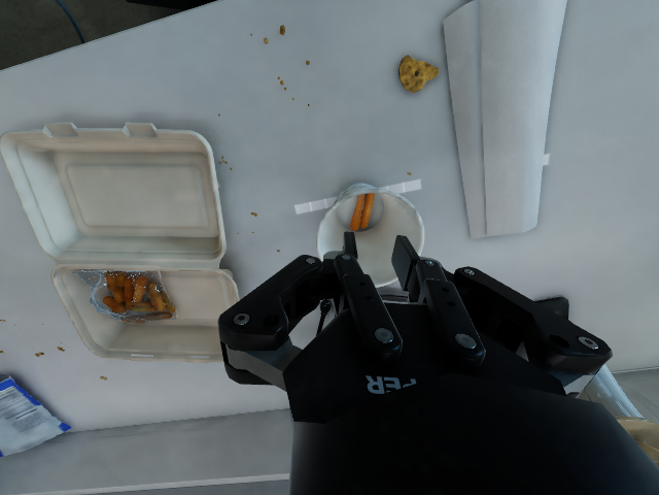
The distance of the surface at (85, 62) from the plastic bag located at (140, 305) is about 28 centimeters.
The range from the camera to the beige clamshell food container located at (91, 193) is 30 centimeters.
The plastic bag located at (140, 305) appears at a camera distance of 33 centimeters.
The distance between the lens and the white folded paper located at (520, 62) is 23 centimeters.
